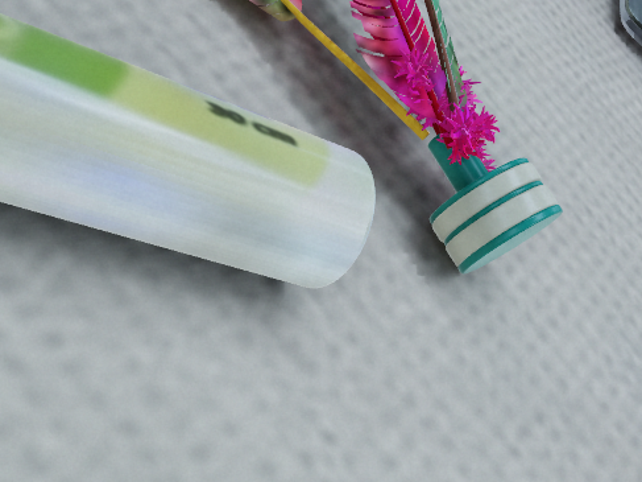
nearest to cam (the surface at (269, 188)|the colourful feather shuttlecock at (492, 223)) - the surface at (269, 188)
distance camera to the surface at (386, 46) - 30.8 cm
the colourful feather shuttlecock at (492, 223) to the surface at (264, 206) dist - 9.7 cm
camera depth of the surface at (264, 206) - 22.4 cm
camera-nearest of the surface at (408, 334) and the surface at (425, 207) - the surface at (408, 334)
the surface at (517, 412) distance from lens - 29.9 cm
the surface at (336, 83) distance from viewpoint - 33.9 cm
